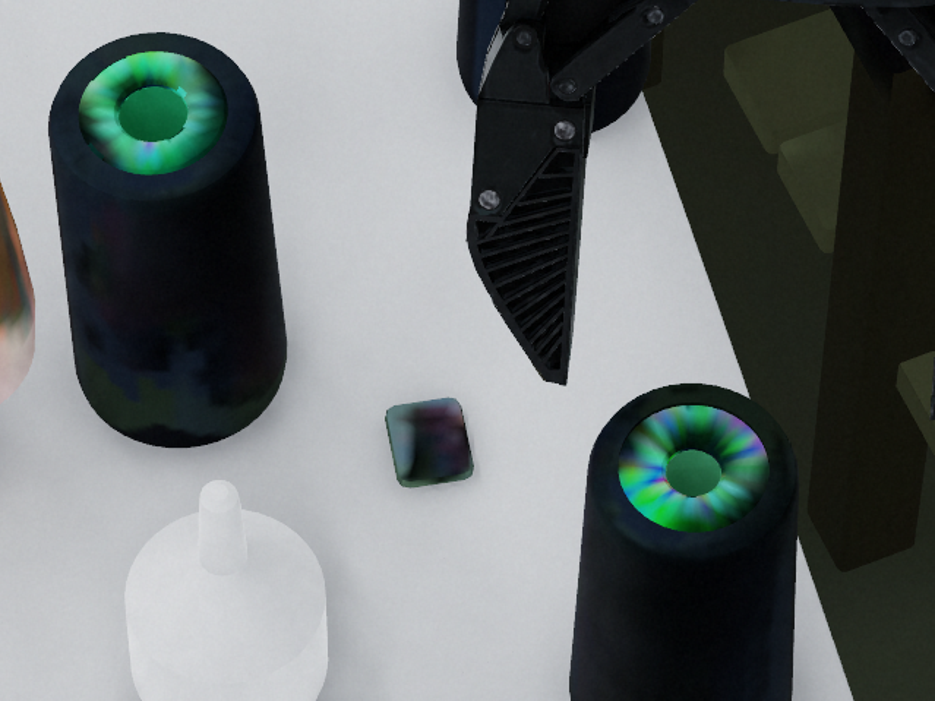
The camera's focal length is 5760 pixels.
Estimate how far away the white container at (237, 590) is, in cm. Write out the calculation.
Physical size ≈ 4.9 cm
Edge pixels: (126, 590), (324, 590)
Apparent size = 324 - 126 = 198 px
Depth = focal length × physical size / apparent size = 5760 × 4.9 / 198 = 142.5 cm
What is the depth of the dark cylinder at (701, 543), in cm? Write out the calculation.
Physical size ≈ 5.1 cm
Edge pixels: (581, 540), (797, 547)
Apparent size = √((797 - 581)² + (547 - 540)²) = 216 px
Depth = focal length × physical size / apparent size = 5760 × 5.1 / 216 = 136.0 cm
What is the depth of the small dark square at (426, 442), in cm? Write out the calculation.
Physical size ≈ 2.0 cm
Edge pixels: (390, 450), (467, 435)
Apparent size = √((467 - 390)² + (450 - 435)²) = 78 px
Depth = focal length × physical size / apparent size = 5760 × 2.0 / 78 = 147.7 cm
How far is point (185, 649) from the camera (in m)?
1.41
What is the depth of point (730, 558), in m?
1.34
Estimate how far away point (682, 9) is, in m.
1.25
